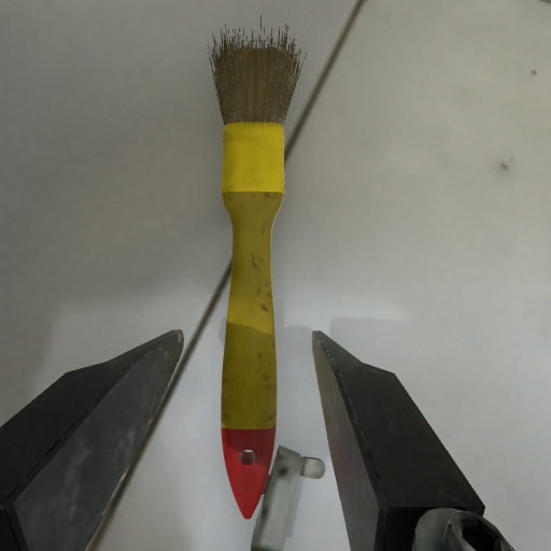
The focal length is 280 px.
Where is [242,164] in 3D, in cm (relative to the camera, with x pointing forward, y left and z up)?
(11.6, 1.4, 4.7)

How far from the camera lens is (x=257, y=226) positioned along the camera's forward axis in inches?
4.40

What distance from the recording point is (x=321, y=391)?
0.074 meters

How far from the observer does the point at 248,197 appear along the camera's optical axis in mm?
114

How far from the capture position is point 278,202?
115 millimetres

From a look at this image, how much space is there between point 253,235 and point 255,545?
10.8 cm

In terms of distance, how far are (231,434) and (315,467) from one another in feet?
0.113

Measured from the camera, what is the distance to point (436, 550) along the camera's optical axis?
0.089 ft

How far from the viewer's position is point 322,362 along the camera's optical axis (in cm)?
7.2

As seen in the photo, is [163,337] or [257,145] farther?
[257,145]

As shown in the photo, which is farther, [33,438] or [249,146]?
[249,146]

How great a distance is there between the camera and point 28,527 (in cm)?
3.5

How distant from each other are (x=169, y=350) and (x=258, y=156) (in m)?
0.084

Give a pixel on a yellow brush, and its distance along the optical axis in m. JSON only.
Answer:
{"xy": [260, 96], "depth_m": 0.121}

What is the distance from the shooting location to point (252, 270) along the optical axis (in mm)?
108

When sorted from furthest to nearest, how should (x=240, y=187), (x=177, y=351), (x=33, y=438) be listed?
(x=240, y=187) → (x=177, y=351) → (x=33, y=438)

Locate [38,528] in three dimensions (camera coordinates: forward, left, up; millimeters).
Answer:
(36, 31, -33)

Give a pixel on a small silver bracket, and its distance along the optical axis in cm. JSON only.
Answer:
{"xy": [277, 522], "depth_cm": 9.4}

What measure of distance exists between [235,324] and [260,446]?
4.3cm
